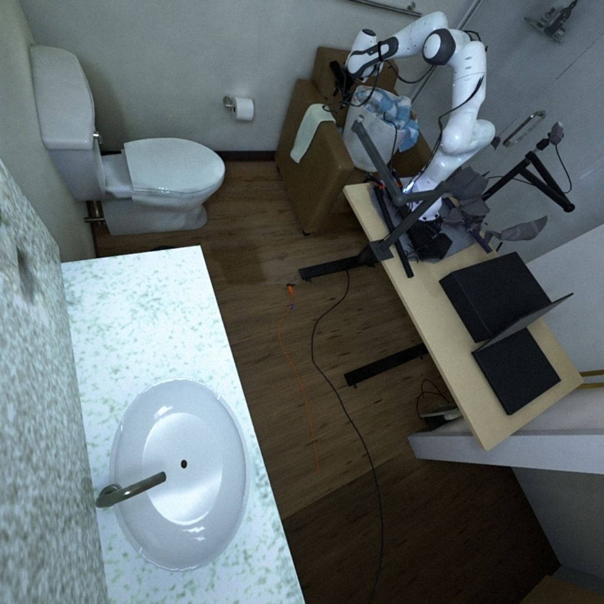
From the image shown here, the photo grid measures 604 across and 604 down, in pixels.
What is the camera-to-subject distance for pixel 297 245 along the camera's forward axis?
2232 mm

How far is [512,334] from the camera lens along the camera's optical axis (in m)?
1.324

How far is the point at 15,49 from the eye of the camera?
3.293ft

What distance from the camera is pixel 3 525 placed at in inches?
14.86

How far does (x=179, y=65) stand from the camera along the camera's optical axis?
1.631 m

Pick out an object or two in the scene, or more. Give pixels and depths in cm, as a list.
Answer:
- toilet paper roll (245, 108): 186.4 cm
- toilet lid (160, 173): 157.8 cm
- laptop (528, 374): 125.9 cm
- pale green towel (317, 112): 176.9 cm

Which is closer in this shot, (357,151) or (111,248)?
(111,248)

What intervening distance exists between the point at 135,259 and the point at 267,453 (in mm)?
1198

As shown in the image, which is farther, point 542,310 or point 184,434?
point 542,310

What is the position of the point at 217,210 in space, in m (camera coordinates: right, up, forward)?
(-0.578, 0.627, 2.124)

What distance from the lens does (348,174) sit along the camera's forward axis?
68.25 inches

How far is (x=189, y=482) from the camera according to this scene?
2.670 ft

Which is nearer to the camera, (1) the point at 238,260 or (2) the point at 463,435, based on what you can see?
(2) the point at 463,435

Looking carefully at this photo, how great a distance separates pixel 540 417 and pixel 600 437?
1.373 feet

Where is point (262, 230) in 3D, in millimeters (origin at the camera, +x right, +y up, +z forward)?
(-281, 506, 2181)

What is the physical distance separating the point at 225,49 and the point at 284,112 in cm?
56.1

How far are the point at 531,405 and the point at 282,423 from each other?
3.821 feet

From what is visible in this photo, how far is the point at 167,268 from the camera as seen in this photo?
0.992m
